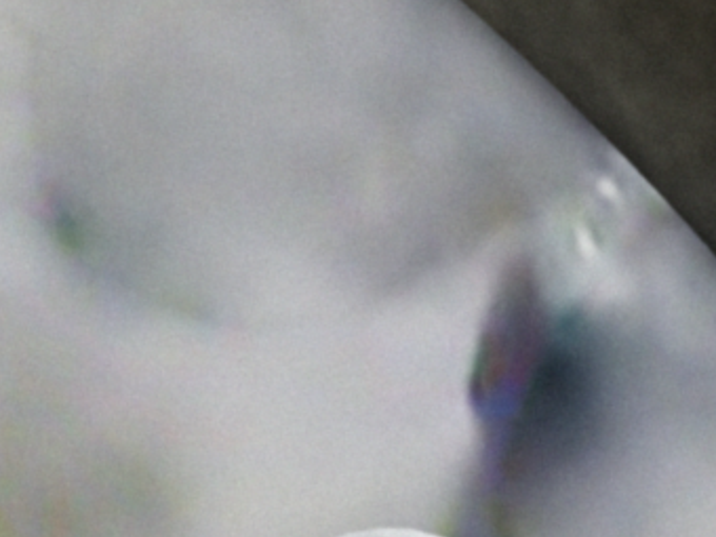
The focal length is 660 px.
Could you estimate how far pixel column 704, row 194 is from the camera, in inches? Tell me briefly.
=> Approximately 5.2 inches.
Could you estimate how far pixel column 561, row 9 is from the camera, in inches? Tell me briefly.
=> Approximately 4.9 inches.
Could you estimate how far pixel column 662, row 146 is from the camera, in inches? Tell me briefly.
=> Approximately 5.3 inches.
Could you estimate how far pixel column 634, row 102 is from the camera, in inches? Tell me briefly.
=> Approximately 5.1 inches.
Could you estimate how far pixel column 533, row 47 is from the camera, in inches? Tell me briefly.
=> Approximately 5.7 inches.
Pixel column 662, row 146 to pixel column 561, row 9, how far, in inches? Tell me briefly.
=> It's about 1.5 inches.
Estimate the distance that separates pixel column 704, row 194 and pixel column 634, row 102. I need it in inches. Tell me briefly.
=> roughly 1.1 inches
